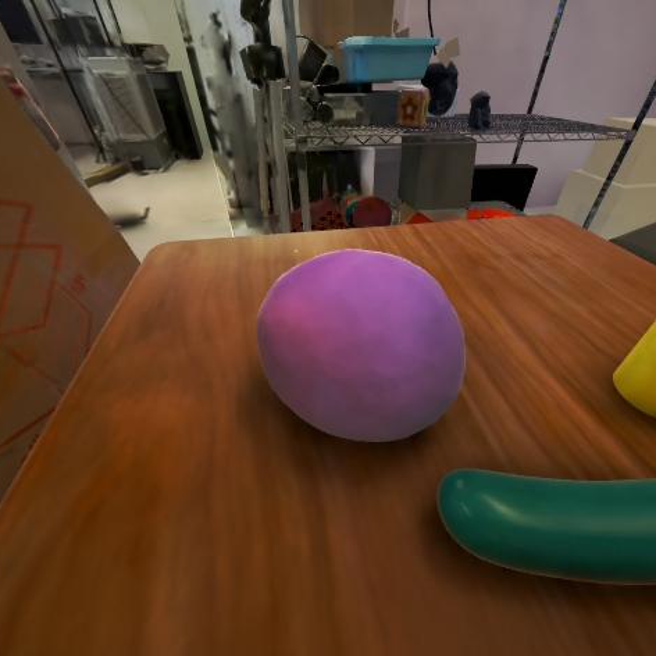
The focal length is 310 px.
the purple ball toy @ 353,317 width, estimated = 6 centimeters
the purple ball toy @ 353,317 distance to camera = 8 centimeters
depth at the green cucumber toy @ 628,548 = 7 centimeters
